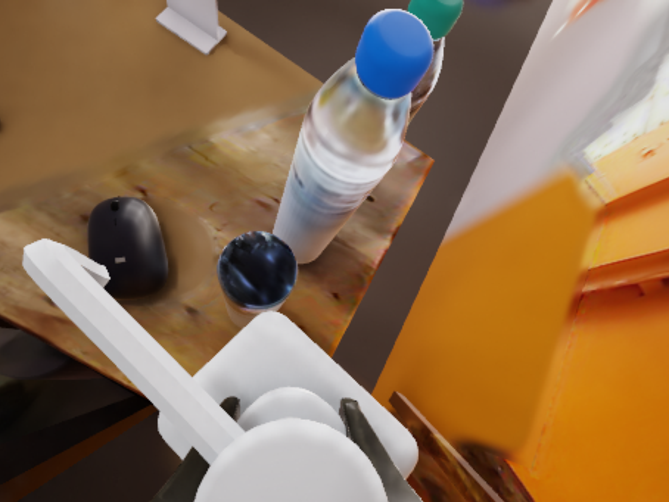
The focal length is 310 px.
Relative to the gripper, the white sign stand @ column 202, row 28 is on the left.
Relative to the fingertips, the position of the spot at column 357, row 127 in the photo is higher.
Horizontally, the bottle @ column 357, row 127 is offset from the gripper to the right.
